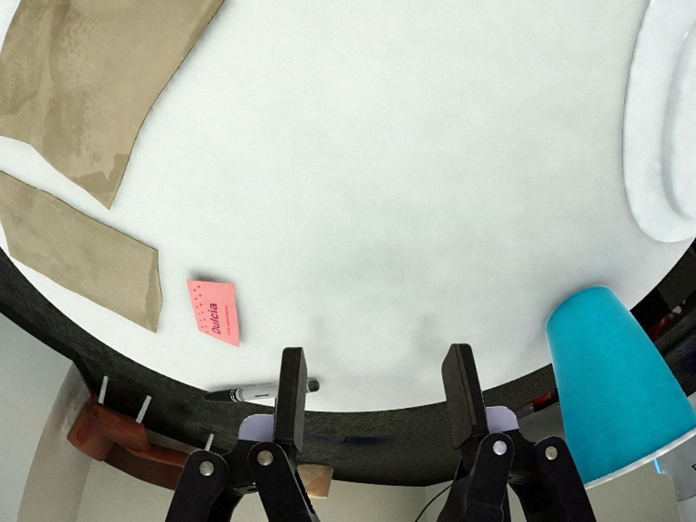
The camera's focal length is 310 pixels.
Give me the range from the camera to the blue cup at pixel (621, 414).

10.0 cm

Report the depth value at the pink packet at pixel (219, 303).

17.9 cm

Estimate how far the brown napkin at pixel (69, 236) lies from the blue cup at pixel (621, 414) in the physical scene.

33.1 cm

